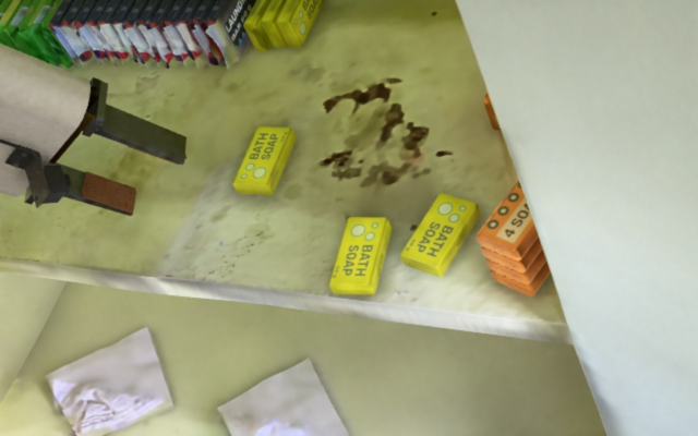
Work out how far the yellow soap box at 256,172 is from the camera's viewpoint. Report lengths in feet. Format: JSON
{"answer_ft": 3.6}
How far away does the surface at 140,57 sit from the point where this was shot? Report lengths in feet. Format: JSON
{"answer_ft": 4.2}
How far back from the lens is the surface at 277,1? Report lengths in feet. Format: JSON
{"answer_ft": 4.0}
Need depth of the dark soap pack at 57,15 from the camera. Report lengths in feet. Format: JSON
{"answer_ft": 4.2}
